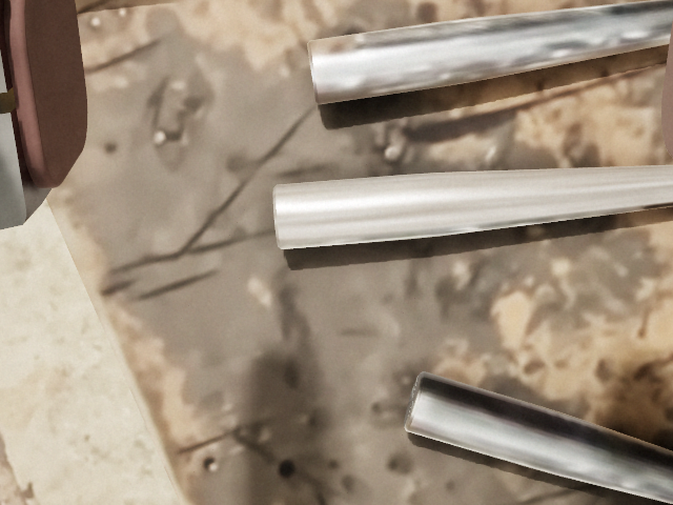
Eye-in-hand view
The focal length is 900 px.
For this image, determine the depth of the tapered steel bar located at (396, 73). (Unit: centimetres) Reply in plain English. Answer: Looks like 28.7 centimeters.
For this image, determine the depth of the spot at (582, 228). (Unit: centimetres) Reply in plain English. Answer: Looks like 30.7 centimeters.
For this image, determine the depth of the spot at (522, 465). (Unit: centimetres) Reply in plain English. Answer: Looks like 29.9 centimeters.
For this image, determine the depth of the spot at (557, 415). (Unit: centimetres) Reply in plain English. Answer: Looks like 29.8 centimeters.
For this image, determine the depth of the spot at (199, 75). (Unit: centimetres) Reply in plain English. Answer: Looks like 30.8 centimeters.
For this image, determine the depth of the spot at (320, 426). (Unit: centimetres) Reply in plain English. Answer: Looks like 31.2 centimeters.
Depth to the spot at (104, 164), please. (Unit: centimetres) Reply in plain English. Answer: About 31.0 centimeters.
